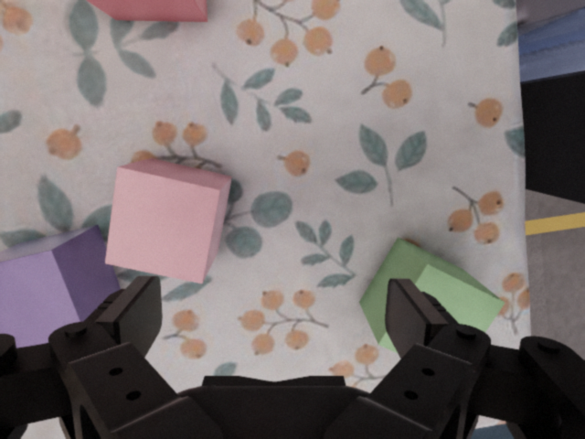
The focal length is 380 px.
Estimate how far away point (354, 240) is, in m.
0.343
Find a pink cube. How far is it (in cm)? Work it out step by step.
Position in the image: (159, 214)
Endpoints: (111, 207), (221, 230)
Span in the image = sqrt((221 - 111)**2 + (230 - 207)**2) = 112 px
Real span ~ 8.2 cm
Depth = focal length * real span / span in the image = 380 * 8.2 / 112 = 27.8 cm
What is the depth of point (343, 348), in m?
0.367
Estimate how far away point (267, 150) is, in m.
0.321
